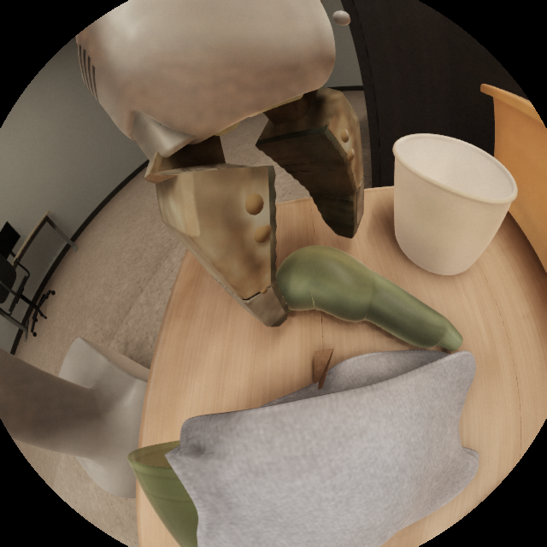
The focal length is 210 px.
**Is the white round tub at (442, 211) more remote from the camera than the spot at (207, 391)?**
No

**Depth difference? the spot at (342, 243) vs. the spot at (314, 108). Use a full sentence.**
The distance from the camera to the spot at (342, 243) exceeds that to the spot at (314, 108) by 0.103 metres.

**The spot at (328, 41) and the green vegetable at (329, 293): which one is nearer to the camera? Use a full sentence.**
Checking the spot at (328, 41) against the green vegetable at (329, 293), the one with less depth is the spot at (328, 41).

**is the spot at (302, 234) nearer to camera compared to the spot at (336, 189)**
No

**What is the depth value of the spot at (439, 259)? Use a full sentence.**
Relative to the camera, the spot at (439, 259) sits at a depth of 0.116 metres.

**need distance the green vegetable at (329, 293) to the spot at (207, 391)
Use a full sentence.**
From the green vegetable at (329, 293) to the spot at (207, 391) it is 0.112 metres.

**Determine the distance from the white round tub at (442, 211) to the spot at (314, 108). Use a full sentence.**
From the white round tub at (442, 211) to the spot at (314, 108) it is 0.087 metres.

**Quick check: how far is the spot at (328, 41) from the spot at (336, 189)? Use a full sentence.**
A string stretched from the spot at (328, 41) to the spot at (336, 189) would measure 0.082 metres.

